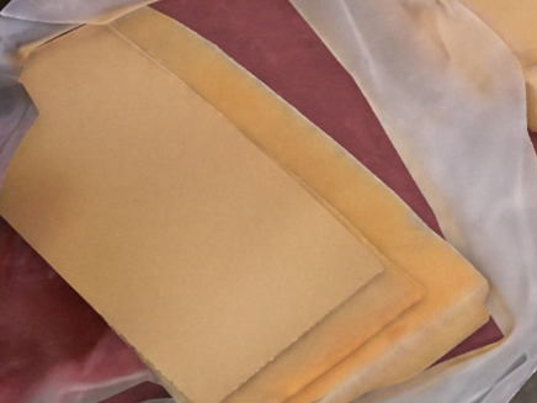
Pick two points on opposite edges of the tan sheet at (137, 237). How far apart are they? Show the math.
True size ≈ 27.3 cm
Edges: (82, 295), (239, 132)
Apparent size = √((239 − 82)² + (295 − 132)²) = 226 px
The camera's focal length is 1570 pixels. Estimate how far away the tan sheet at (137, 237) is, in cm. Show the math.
Distance from the camera = focal length × true size / apparent size = 1570 × 27.3 / 226 = 189.7 cm
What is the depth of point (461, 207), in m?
1.778
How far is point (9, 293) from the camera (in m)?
1.841
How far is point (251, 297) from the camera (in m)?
1.711
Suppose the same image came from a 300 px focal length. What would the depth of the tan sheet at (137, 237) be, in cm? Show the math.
Distance from the camera = focal length × true size / apparent size = 300 × 27.3 / 226 = 36.2 cm
